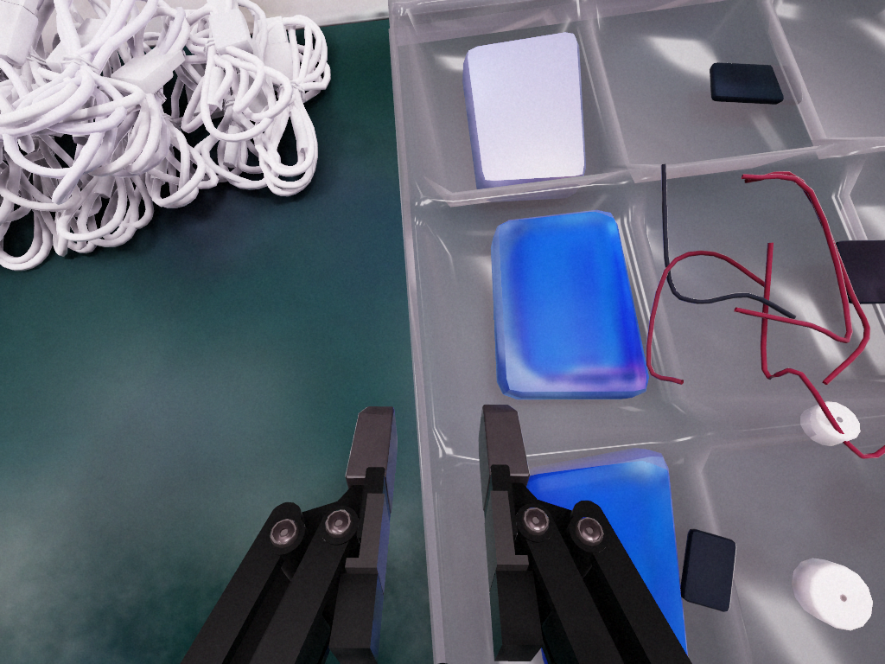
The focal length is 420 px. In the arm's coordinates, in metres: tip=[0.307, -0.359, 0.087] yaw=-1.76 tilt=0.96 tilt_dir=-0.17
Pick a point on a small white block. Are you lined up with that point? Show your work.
Small white block: at (537, 134)
Where the gripper would land, going straight down: (441, 421)
Gap right in the picture ≈ 0.040 m
Gap up in the picture ≈ 0.118 m
Picture right, in the arm's axes = (cos(yaw), sin(yaw)) = (cos(-1.76), sin(-1.76)) = (-0.188, -0.982)
Picture up, in the arm's axes = (-sin(yaw), cos(yaw)) = (0.982, -0.188)
Move = gap right × picture right + gap up × picture up = 0.040 × (-0.188, -0.982) + 0.118 × (0.982, -0.188) = (0.108, -0.061) m
Target = tip + move = (0.307, -0.359) + (0.108, -0.061) = (0.415, -0.420) m
Distance to move = √(0.108² + (-0.061)²) = 0.124 m
Lined up (within 0.02 m)? 0.124 ≥ 0.02, so no
